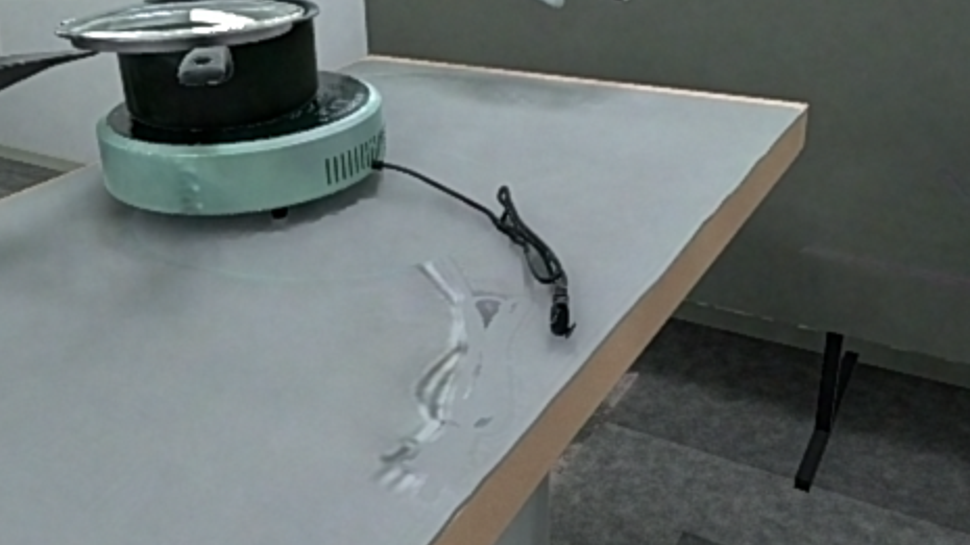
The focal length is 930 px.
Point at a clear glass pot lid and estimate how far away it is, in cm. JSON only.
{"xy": [172, 15], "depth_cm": 67.7}
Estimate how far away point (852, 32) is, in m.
1.405
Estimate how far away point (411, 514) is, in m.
0.454
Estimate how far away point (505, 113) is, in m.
1.039
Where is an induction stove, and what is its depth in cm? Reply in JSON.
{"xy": [234, 174], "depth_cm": 75.5}
